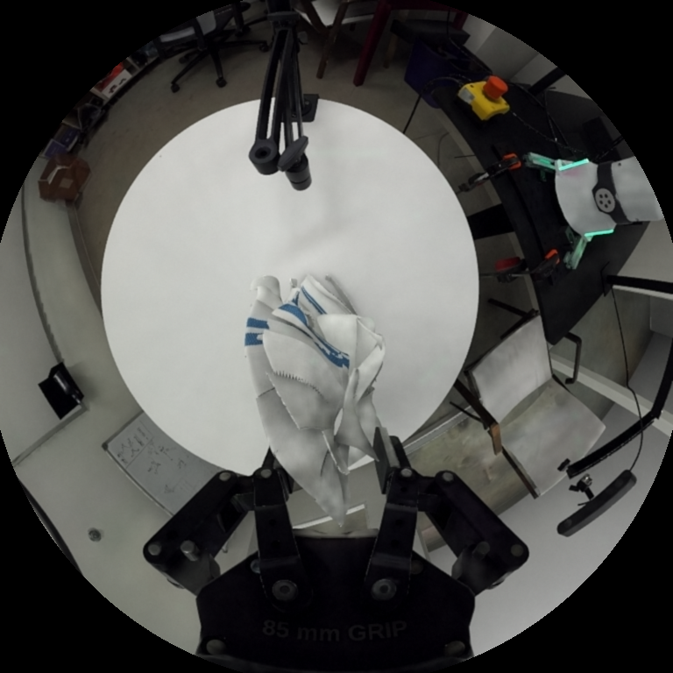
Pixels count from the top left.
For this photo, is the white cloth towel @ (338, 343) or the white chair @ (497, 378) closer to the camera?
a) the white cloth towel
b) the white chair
a
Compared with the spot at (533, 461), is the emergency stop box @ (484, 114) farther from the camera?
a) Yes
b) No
b
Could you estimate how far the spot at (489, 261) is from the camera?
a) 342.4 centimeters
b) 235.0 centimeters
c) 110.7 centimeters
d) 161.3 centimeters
c
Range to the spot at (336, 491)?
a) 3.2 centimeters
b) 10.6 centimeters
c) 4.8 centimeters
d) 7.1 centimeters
b
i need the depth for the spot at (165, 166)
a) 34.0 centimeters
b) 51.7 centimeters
a
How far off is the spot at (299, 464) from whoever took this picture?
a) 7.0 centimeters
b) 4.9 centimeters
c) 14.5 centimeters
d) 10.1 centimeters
d
